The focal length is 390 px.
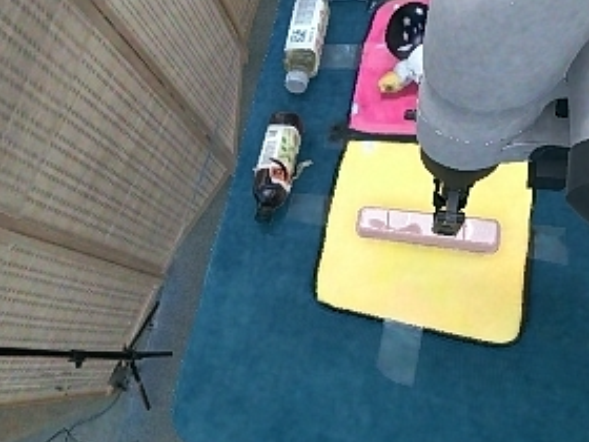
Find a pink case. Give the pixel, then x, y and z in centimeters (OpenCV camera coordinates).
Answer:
[482, 236], at (25.5, 2.5, 56.4)

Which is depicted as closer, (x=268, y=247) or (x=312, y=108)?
(x=268, y=247)

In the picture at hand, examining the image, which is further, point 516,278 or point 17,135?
point 17,135

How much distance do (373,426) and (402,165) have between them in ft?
1.31

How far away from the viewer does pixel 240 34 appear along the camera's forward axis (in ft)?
5.58

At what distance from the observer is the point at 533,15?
0.20 meters

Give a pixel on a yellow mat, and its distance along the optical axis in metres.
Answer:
(482, 283), 0.569 metres

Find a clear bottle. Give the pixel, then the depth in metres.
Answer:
[308, 24], 0.724 metres

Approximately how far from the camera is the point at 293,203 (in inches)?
26.77

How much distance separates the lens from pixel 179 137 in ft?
4.02

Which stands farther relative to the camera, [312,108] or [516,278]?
[312,108]

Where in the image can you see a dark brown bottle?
(287,139)

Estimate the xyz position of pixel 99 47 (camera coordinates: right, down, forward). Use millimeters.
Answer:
(-456, -393, 877)

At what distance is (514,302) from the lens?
1.814 ft

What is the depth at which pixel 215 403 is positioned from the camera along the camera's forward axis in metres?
0.60

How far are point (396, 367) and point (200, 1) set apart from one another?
133.2 centimetres

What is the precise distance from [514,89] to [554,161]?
123 millimetres

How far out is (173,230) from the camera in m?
1.42

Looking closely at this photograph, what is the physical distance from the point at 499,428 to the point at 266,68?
2.340 feet

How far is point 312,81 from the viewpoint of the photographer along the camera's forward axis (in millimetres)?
754

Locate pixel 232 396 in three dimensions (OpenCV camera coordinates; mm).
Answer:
(-105, 279, 595)
